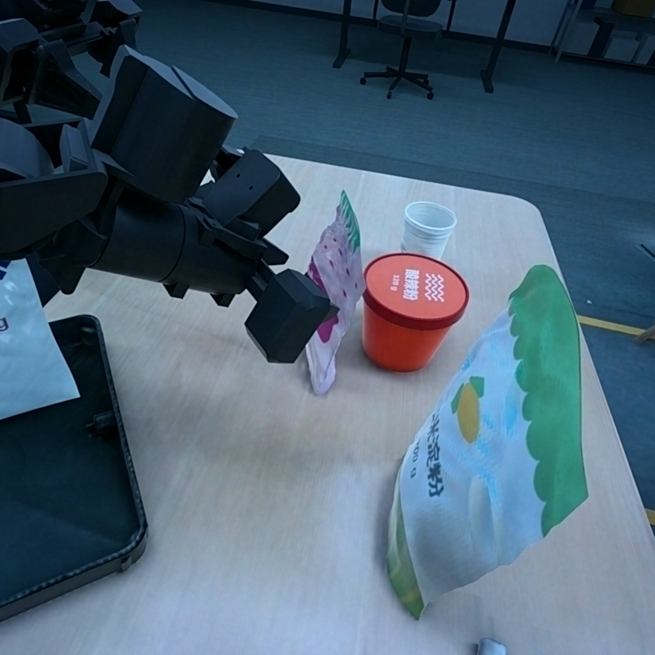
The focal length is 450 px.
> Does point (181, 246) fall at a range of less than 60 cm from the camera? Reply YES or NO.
YES
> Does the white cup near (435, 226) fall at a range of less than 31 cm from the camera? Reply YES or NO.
NO
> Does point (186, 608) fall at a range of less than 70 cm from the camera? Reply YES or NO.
YES
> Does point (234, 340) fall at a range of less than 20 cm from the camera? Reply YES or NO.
NO
